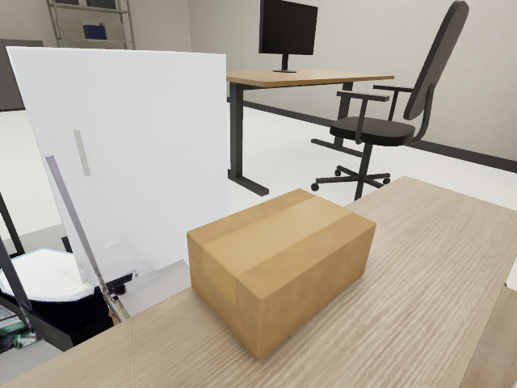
object width the cardboard box at (280, 262) = 16 cm
the cardboard box at (280, 262) depth (from camera) = 21 cm
